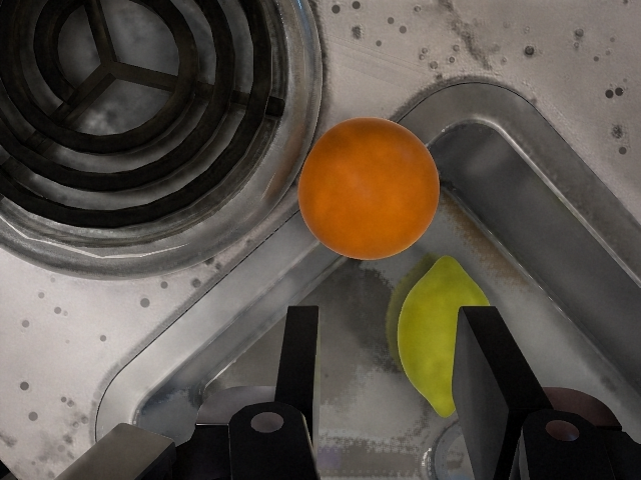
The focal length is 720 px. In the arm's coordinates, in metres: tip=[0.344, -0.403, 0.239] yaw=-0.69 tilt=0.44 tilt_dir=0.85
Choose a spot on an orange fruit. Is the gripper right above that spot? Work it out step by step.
Orange fruit: at (367, 198)
Going straight down, the gripper lands at: (346, 307)
Offset right in the image ≈ 0.001 m
Offset up in the image ≈ 0.037 m
Image right, in the arm's axes = (cos(yaw), sin(yaw)) = (cos(-0.69), sin(-0.69)) = (0.771, -0.637)
Image up, in the arm's axes = (-sin(yaw), cos(yaw)) = (0.637, 0.771)
Move = offset right * image right + offset up * image up = 0.001 * (0.771, -0.637) + 0.037 * (0.637, 0.771) = (0.024, 0.028) m
Goal = tip + move = (0.344, -0.403) + (0.024, 0.028) = (0.368, -0.375) m
Length of the move = sqrt(0.024^2 + 0.028^2) = 0.037 m
Lined up (within 0.02 m)? 0.037 >= 0.02, so no
